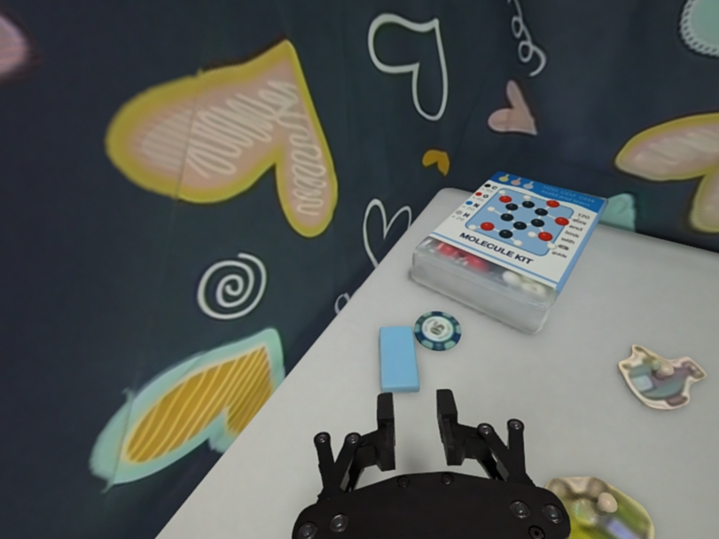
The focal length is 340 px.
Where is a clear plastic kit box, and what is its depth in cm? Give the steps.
Pixel: (441, 280)
Edges: (412, 273), (544, 322)
Size in the image = sqrt((544 - 412)**2 + (322 - 273)**2) = 141 px
Actual size ~ 12.6 cm
Depth = focal length * actual size / size in the image = 340 * 12.6 / 141 = 30.4 cm
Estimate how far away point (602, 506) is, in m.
0.198
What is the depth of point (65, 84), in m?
0.120
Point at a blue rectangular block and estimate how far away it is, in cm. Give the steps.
Pixel: (399, 345)
Edges: (380, 360), (416, 359)
Size in the image = sqrt((416 - 380)**2 + (360 - 359)**2) = 36 px
Actual size ~ 2.9 cm
Depth = focal length * actual size / size in the image = 340 * 2.9 / 36 = 27.4 cm
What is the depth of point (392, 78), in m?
0.288
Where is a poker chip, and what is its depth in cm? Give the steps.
Pixel: (430, 328)
Edges: (414, 331), (460, 331)
Size in the image = 460 - 414 = 46 px
Actual size ~ 4.0 cm
Depth = focal length * actual size / size in the image = 340 * 4.0 / 46 = 29.6 cm
